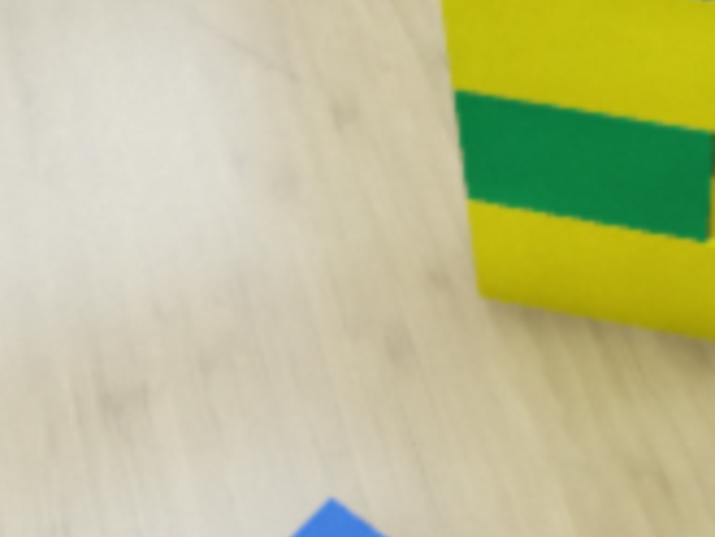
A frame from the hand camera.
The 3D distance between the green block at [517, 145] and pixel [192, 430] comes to 113 millimeters.
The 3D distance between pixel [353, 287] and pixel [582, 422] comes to 79 millimeters.
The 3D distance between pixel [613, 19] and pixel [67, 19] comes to 240 millimeters.
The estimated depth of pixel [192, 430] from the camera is 430 millimeters.
